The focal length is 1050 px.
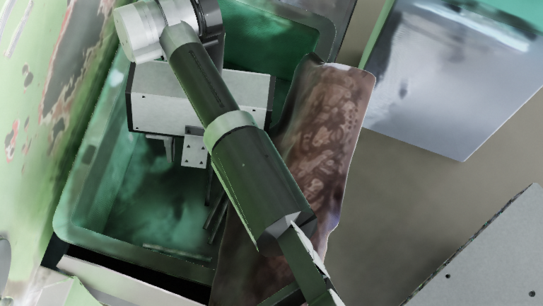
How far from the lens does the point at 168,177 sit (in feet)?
4.407

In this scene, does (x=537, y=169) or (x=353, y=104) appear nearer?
(x=353, y=104)

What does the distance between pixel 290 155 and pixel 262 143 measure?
22.1 cm

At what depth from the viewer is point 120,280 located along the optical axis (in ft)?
3.506

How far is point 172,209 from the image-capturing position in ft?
4.376

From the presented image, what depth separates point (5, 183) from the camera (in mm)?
1040

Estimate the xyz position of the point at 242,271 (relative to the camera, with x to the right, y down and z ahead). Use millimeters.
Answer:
(-29, 118, 1046)

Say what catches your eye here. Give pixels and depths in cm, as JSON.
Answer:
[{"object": "metal rod", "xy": [206, 197], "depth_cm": 133.3}]

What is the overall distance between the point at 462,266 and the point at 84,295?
816 mm

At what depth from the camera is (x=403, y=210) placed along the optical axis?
91.73 inches

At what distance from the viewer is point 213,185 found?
4.409ft

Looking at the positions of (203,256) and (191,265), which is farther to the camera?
(203,256)

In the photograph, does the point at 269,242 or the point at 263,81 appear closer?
the point at 269,242

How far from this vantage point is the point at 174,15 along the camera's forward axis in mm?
943

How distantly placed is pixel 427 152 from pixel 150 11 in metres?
1.497

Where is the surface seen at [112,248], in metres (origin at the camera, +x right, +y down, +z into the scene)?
(-0.171, 0.103, 1.129)

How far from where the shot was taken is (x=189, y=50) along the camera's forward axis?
0.921 m

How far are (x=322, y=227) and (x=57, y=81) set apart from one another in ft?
1.045
